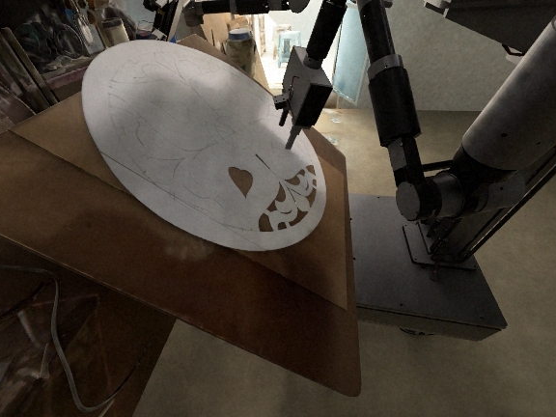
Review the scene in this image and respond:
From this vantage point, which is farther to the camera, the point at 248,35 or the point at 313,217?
the point at 248,35

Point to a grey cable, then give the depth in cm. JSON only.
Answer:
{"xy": [77, 400], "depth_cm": 24.6}

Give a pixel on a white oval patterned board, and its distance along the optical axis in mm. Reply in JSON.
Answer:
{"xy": [184, 135], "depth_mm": 478}

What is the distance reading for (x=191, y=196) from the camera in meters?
0.415

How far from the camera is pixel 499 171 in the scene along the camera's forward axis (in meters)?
0.281

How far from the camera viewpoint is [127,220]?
0.332 meters

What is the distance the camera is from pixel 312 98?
45.6 cm

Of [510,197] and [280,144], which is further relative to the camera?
[280,144]

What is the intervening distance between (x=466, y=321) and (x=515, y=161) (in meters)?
0.680

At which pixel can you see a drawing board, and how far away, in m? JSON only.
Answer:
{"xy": [306, 328], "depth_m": 0.437}

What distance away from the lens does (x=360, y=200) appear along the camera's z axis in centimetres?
107.8

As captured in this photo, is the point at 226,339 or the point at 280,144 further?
the point at 280,144

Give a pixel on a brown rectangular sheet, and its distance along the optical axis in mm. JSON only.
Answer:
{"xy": [313, 265], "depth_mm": 524}

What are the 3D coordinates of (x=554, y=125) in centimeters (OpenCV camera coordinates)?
(22.7, -6.9, 22.5)

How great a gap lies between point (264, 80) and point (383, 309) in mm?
1614

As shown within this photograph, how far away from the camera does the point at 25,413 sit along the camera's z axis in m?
0.220

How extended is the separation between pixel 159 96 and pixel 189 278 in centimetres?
39.1

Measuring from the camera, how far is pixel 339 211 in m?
0.703

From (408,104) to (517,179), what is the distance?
0.165 m

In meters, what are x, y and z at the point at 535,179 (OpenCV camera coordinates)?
(0.597, -0.070, 0.633)

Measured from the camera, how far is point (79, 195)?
30.8 centimetres
